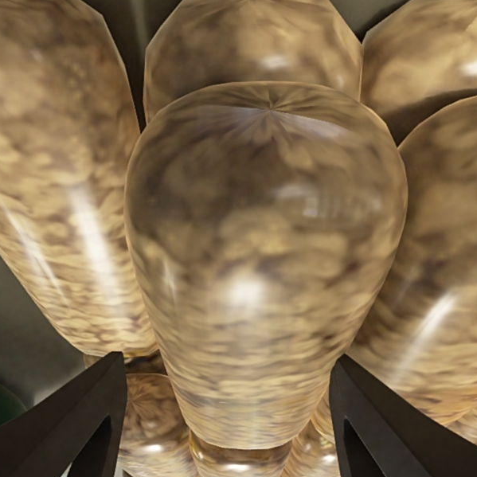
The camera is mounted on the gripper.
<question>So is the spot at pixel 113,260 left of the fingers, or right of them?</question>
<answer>Left.</answer>
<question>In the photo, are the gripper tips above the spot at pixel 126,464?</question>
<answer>Yes.</answer>
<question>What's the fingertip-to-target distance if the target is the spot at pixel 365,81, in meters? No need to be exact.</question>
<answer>0.07 m.</answer>
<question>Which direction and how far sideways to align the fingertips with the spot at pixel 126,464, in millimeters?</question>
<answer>48 mm to the left.</answer>
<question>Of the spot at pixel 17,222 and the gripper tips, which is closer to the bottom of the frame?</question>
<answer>The gripper tips.</answer>
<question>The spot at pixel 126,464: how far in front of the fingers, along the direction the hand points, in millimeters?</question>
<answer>64 mm.</answer>
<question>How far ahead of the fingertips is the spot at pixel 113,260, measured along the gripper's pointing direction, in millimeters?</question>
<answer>24 mm.</answer>
